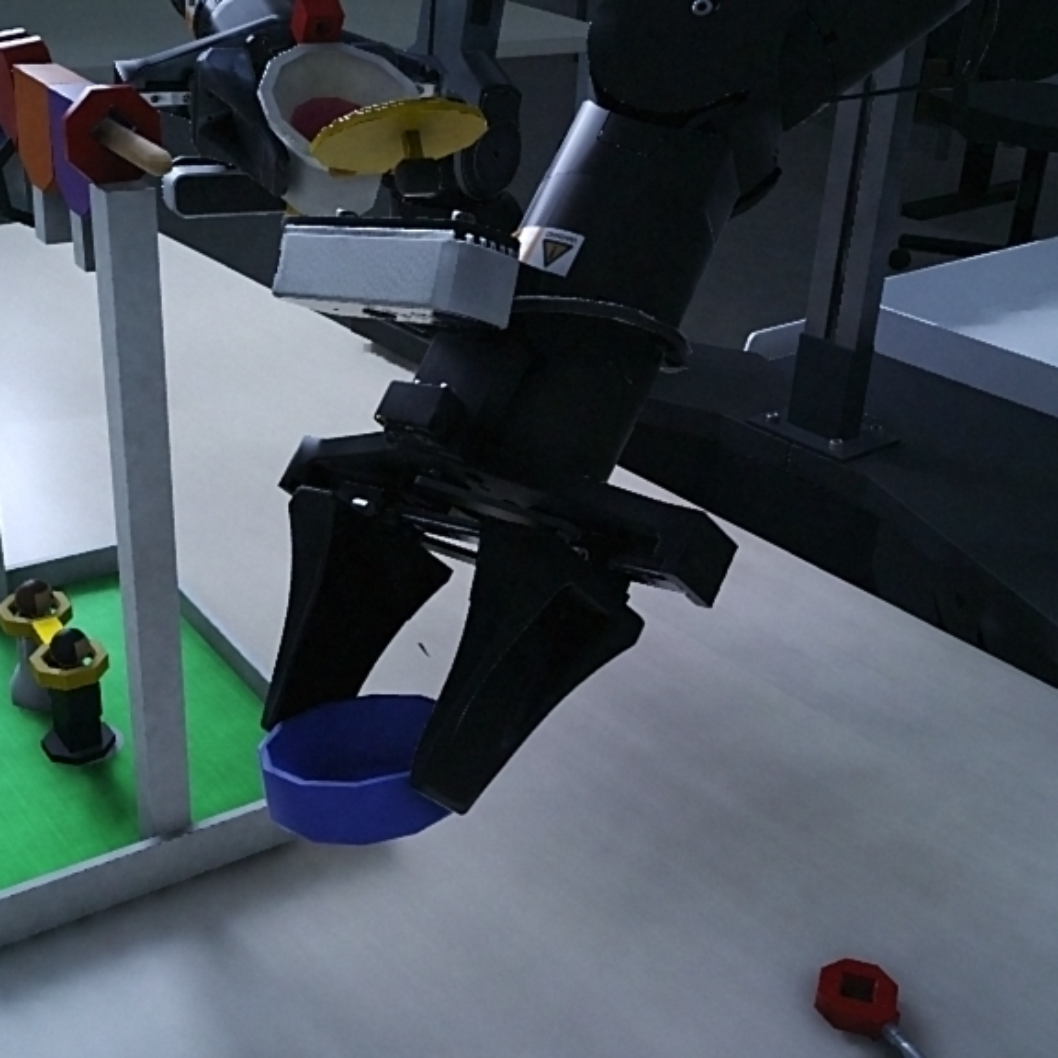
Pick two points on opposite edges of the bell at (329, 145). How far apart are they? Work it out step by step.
Actual size ≈ 8.0 cm
Opposite edges: (286, 201), (392, 64)
Size in the image = √((392 − 286)² + (201 − 64)²) = 173 px
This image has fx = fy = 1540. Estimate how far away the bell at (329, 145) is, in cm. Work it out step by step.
Depth = focal length × actual size ÷ size in the image = 1540 × 8.0 ÷ 173 = 71.2 cm
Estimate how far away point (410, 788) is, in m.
0.41
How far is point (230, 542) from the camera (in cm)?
83.9
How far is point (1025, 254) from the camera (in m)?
1.34
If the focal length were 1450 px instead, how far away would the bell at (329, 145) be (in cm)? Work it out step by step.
Depth = focal length × actual size ÷ size in the image = 1450 × 8.0 ÷ 173 = 67.1 cm
